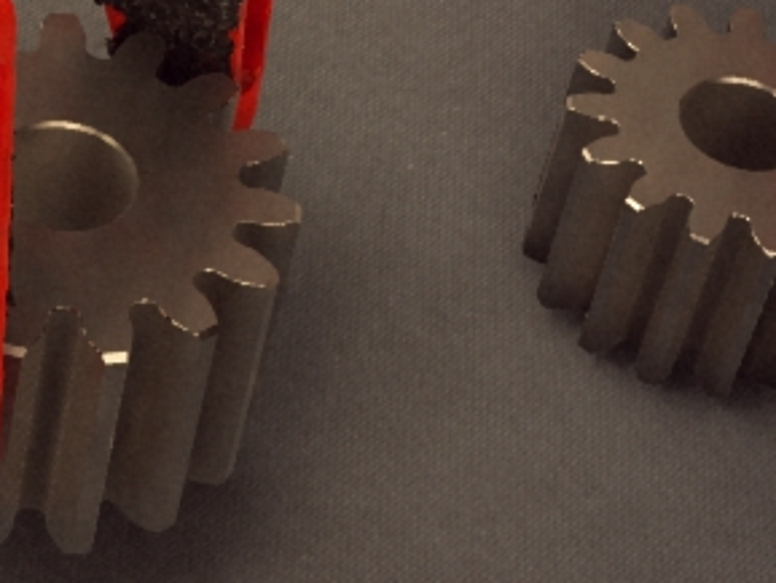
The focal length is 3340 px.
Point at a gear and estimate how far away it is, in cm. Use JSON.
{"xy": [643, 181], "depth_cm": 38.5}
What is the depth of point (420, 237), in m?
0.411
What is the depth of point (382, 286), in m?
0.405
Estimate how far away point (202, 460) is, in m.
0.361
